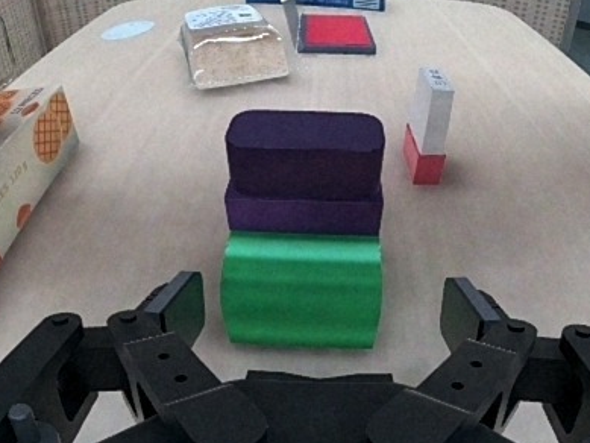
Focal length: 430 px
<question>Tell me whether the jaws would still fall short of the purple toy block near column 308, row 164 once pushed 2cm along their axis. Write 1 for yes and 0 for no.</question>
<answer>0</answer>
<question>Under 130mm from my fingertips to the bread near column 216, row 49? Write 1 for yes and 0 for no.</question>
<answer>0</answer>
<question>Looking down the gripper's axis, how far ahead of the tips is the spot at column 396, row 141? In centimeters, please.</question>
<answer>16.0cm.</answer>
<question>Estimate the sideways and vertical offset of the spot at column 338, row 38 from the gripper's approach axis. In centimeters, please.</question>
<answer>1.3cm to the right, 15.1cm up.</answer>
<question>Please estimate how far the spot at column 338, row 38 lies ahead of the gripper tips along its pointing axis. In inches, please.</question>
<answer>12.7in.</answer>
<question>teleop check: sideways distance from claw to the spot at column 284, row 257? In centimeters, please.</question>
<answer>1.5cm to the left.</answer>
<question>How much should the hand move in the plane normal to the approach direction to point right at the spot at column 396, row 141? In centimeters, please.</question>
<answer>5.0cm to the right, 4.7cm up.</answer>
